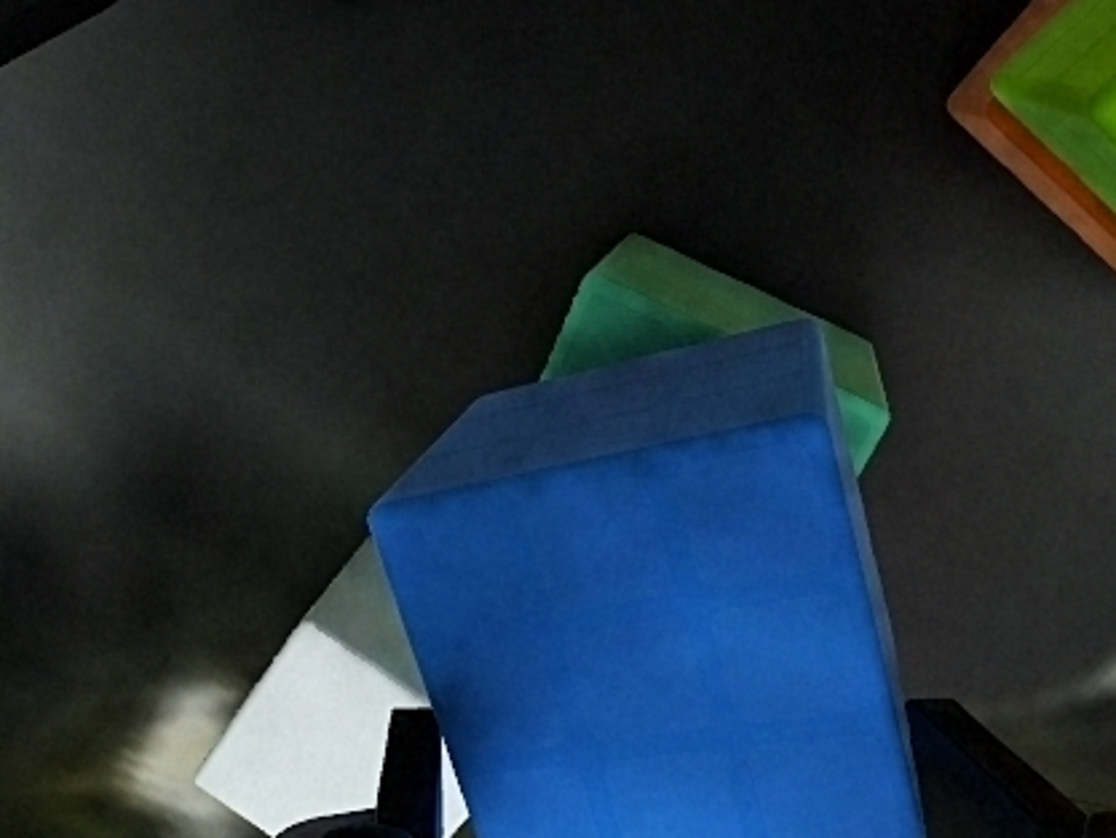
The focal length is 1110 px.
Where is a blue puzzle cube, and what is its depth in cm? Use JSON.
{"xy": [600, 633], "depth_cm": 13.7}
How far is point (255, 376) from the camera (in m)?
0.28
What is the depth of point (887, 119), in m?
0.22
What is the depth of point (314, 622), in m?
0.23
